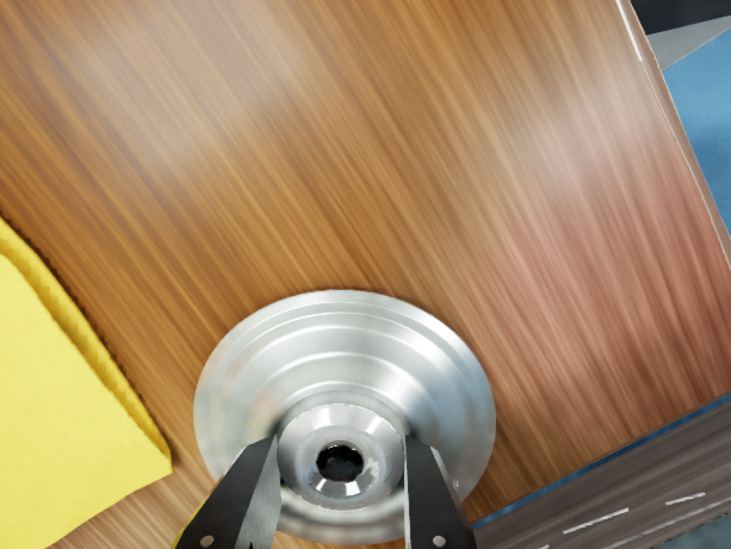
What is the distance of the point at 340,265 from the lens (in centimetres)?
14.1

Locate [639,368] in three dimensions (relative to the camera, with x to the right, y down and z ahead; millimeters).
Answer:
(82, 28, 147)

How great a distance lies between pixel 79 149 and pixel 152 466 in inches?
3.77

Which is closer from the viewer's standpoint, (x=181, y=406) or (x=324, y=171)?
(x=324, y=171)

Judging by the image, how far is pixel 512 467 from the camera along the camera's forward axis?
161mm

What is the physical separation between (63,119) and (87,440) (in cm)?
9.3

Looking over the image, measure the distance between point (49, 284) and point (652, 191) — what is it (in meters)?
0.167

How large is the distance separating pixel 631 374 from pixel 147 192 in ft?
0.487

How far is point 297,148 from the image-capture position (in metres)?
0.130

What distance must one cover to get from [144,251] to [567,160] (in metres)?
0.117

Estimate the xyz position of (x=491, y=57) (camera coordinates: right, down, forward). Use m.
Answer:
(0.031, -0.054, 0.120)

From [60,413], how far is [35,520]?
0.043 meters

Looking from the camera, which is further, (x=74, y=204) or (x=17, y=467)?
(x=17, y=467)

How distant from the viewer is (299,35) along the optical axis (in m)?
0.121

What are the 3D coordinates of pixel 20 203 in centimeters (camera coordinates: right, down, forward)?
(-9.3, -2.0, 13.9)

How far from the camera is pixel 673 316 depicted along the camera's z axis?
141mm

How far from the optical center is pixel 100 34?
0.404ft

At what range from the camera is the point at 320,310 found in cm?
13.9

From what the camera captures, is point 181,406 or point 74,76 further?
point 181,406

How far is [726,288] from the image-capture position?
5.41 inches

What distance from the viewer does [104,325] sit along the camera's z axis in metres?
0.150
